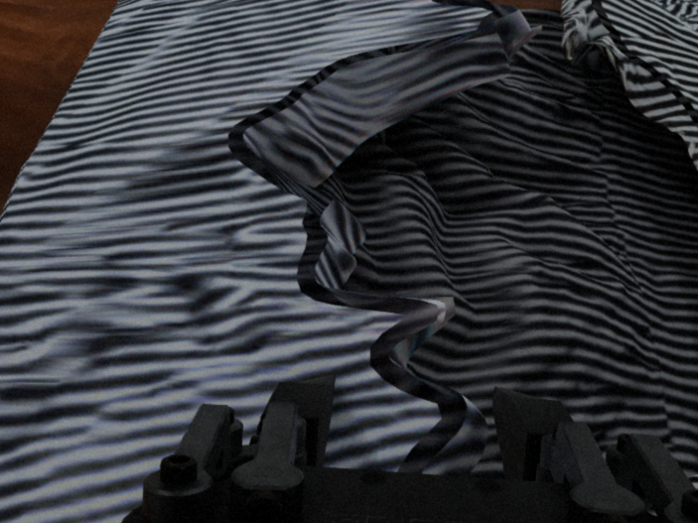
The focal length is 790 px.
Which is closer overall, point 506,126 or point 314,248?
point 314,248

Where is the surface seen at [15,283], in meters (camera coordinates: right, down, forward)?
(-0.112, 0.007, 0.270)

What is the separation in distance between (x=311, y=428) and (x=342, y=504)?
0.047 meters

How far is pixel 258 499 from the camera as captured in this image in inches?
4.48

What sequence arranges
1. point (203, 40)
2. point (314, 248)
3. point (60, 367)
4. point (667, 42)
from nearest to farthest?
1. point (60, 367)
2. point (314, 248)
3. point (203, 40)
4. point (667, 42)

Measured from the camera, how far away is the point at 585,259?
1.088 feet

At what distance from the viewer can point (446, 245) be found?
347mm

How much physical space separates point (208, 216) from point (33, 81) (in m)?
0.207

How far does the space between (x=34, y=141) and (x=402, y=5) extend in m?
0.193

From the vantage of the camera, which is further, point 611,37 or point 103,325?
point 611,37

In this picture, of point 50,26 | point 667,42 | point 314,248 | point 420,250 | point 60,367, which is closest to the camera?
point 60,367

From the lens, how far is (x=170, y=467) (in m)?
0.115

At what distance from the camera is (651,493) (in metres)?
0.130

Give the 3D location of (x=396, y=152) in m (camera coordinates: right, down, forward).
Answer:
(0.023, -0.053, 0.380)

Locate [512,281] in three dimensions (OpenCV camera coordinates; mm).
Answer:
(66, 8, 314)

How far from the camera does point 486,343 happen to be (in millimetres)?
304

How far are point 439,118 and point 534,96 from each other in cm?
5.1

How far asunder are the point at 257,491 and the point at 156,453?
0.390 ft

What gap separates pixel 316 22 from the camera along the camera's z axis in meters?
0.348

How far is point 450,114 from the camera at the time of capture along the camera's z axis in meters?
0.400

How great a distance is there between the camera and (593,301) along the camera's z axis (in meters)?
0.313

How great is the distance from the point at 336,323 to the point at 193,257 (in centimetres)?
5.7

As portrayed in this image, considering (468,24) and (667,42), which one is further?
(667,42)
